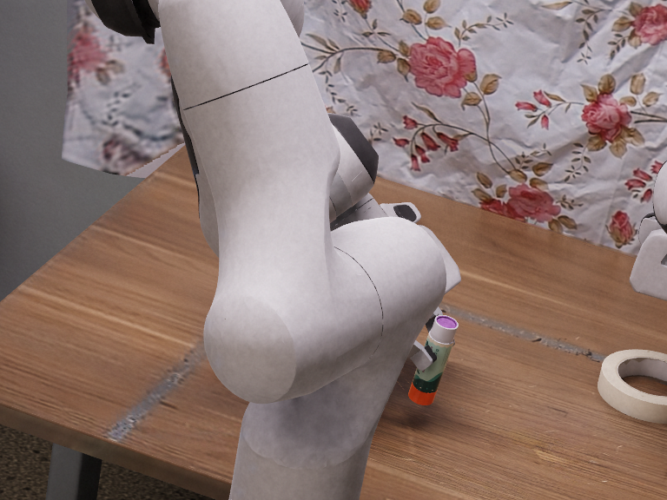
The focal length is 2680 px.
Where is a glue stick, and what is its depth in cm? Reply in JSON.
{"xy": [426, 379], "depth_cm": 269.3}
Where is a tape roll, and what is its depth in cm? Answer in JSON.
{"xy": [611, 368], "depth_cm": 285.8}
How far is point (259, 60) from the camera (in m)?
2.146
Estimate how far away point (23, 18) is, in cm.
412.8
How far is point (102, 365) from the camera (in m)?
2.726
